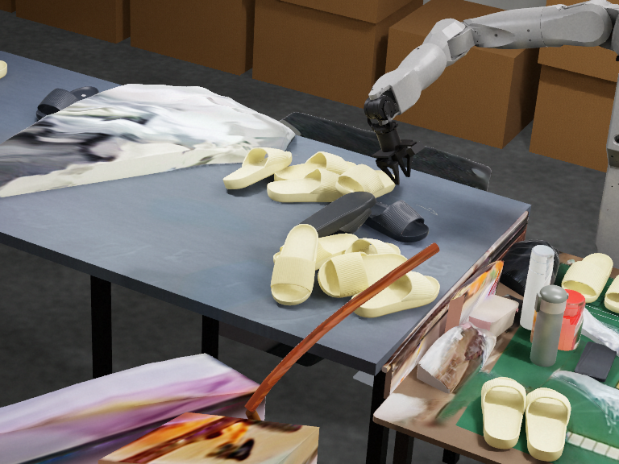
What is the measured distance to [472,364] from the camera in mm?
3462

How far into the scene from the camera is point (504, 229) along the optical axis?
391.7cm

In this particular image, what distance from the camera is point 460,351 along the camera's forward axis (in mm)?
3468

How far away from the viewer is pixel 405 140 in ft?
12.614

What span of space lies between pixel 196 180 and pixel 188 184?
3.9cm

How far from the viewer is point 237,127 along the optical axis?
4.234 metres

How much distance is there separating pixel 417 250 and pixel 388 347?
49.2 cm

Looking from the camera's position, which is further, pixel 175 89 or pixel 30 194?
pixel 175 89

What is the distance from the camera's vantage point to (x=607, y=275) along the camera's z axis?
151.24 inches

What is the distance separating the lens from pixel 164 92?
4456 mm

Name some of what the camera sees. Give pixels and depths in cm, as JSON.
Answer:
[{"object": "black slipper", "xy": [410, 223], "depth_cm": 388.2}, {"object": "snack bag", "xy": [480, 285], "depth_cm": 358.5}]

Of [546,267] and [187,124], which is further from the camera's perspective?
[187,124]

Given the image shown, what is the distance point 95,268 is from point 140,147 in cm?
58.1

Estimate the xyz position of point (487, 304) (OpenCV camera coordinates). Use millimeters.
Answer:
(463, 188, 3650)

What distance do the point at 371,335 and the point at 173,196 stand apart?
85.8 centimetres

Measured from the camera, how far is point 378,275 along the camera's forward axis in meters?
3.587

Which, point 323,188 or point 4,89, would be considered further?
point 4,89

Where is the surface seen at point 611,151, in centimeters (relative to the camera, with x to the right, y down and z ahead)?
(84.0, -22.6, 390.0)
